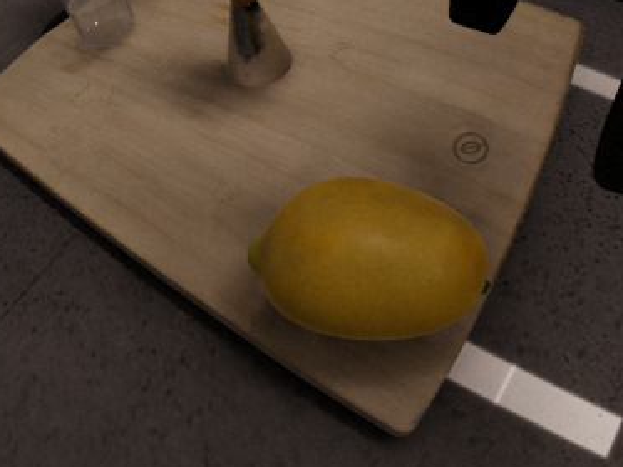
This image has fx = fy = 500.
Prompt: Determine whether the yellow lemon at (327, 250) is positioned farther from the camera than the clear beaker at (97, 27). (yes/no)
Response: no

Prompt: Checking: how far is the point at (449, 415) from my camera right now?
Response: 0.201 metres or so.

Prompt: please estimate depth for the point at (247, 375)
Response: Roughly 0.219 metres.

